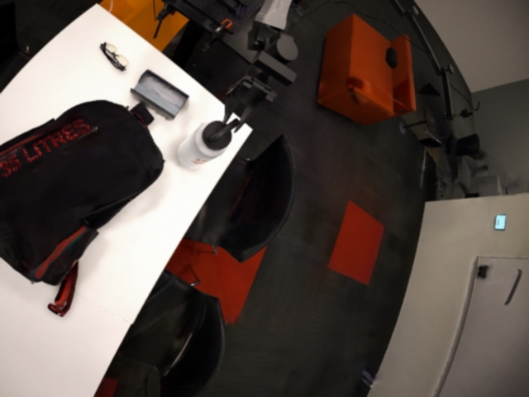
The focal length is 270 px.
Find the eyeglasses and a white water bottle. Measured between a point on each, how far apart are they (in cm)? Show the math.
Eyeglasses: pixel (122, 64), depth ≈ 67.3 cm
White water bottle: pixel (197, 153), depth ≈ 64.7 cm
Difference in the image plane ≈ 40.4 cm
Depth difference = 67.3 − 64.7 = 2.6 cm
Total distance = √(difference in the image plane² + depth difference²) = √(40.4² + 2.6²) = 40.5 cm
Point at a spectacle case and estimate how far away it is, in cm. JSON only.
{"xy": [167, 103], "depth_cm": 76.4}
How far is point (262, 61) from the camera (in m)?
0.478
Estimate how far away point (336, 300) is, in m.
2.093
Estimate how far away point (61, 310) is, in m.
0.557
